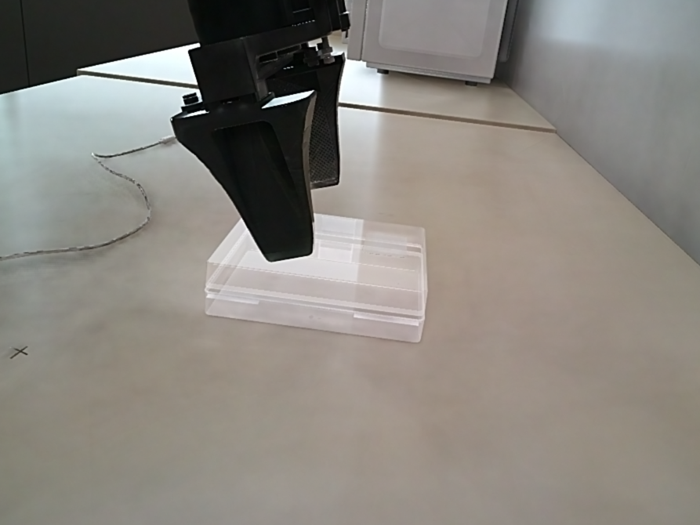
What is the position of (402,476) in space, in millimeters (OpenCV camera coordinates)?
(19, 75, 219)

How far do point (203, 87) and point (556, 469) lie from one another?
0.190m

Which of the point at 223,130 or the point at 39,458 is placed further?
the point at 223,130

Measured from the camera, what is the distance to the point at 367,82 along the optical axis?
1118 millimetres

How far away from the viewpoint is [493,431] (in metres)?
0.246

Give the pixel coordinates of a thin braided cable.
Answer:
(167, 140)

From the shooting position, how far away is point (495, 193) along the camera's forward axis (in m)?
0.560

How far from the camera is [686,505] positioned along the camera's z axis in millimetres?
218

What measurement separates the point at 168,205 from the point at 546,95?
718mm

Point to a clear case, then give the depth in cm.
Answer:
(327, 291), 29.5 cm

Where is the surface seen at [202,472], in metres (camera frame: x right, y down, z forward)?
(-0.050, 0.071, 0.212)

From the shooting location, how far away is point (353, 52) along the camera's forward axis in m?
1.226

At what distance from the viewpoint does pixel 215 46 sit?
0.215 metres

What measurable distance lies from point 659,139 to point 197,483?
0.498 metres

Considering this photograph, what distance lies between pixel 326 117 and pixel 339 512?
224 mm

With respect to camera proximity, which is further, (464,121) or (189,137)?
(464,121)

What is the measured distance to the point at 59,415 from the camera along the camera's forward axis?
0.758 feet

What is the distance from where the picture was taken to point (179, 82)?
90.1 centimetres

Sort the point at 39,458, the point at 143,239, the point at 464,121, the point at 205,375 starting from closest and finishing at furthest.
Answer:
the point at 39,458
the point at 205,375
the point at 143,239
the point at 464,121
